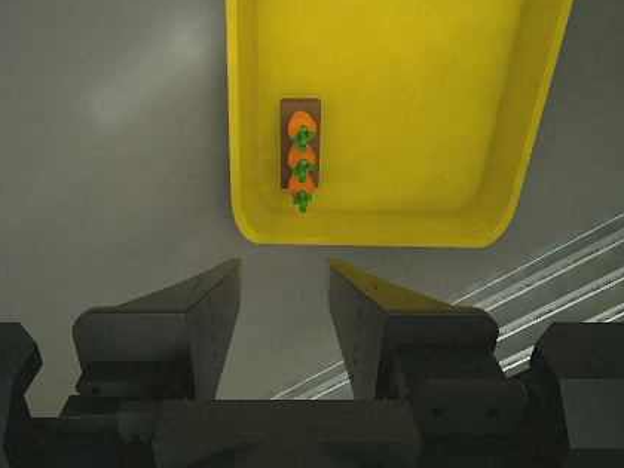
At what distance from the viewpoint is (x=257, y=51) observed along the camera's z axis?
0.250 meters

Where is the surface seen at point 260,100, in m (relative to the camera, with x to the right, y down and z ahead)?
(-0.028, -0.073, 0.263)

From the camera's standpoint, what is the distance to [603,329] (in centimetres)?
11.5

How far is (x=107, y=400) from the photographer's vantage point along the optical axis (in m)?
0.115

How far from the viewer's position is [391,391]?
0.127 m

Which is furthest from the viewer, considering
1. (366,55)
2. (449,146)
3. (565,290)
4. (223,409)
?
(565,290)

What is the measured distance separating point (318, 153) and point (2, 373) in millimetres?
202

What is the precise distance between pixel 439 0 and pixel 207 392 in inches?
8.52

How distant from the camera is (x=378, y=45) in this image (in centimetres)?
25.4

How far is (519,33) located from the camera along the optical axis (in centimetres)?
25.4

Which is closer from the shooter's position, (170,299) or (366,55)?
(170,299)

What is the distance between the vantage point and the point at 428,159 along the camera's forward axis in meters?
0.285

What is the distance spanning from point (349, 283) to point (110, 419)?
76mm

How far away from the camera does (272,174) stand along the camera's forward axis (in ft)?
0.929

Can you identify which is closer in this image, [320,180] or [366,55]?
[366,55]

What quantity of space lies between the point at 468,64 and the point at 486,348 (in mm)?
187

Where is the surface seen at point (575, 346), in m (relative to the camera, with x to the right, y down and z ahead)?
(0.057, 0.025, 0.109)
